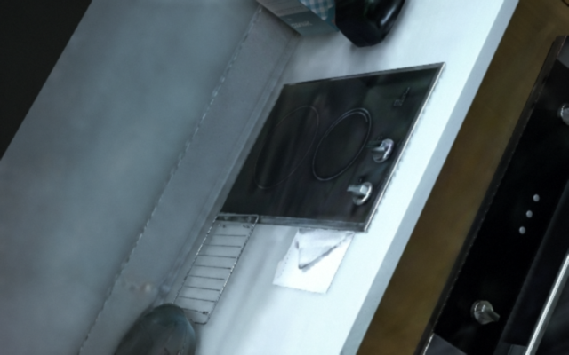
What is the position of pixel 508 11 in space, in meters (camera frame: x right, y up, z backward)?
(0.359, 0.265, -1.832)

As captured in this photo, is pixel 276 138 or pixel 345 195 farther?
pixel 276 138

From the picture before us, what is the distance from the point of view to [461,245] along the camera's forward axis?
1811mm

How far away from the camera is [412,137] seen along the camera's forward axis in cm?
181.9

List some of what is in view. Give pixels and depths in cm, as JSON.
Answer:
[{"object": "hob knob", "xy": [364, 191], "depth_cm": 180.2}, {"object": "oven knob", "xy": [484, 308], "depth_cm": 176.0}, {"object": "paper", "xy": [321, 268], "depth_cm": 181.8}]

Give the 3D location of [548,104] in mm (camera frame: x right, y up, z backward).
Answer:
(432, 120, -1872)

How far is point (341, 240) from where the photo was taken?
1.808 meters

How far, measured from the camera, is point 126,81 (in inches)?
85.70

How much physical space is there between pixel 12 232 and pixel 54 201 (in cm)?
9.7

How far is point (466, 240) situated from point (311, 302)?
26.2 cm

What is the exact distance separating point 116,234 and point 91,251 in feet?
0.192

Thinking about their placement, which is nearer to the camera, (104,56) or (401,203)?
(401,203)

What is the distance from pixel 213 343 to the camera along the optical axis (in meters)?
1.961

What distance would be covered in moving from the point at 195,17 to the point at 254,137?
0.862ft

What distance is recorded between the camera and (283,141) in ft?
7.045

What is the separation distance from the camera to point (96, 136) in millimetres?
2145

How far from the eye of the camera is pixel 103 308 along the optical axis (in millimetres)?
2135

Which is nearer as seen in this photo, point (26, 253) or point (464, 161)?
point (464, 161)
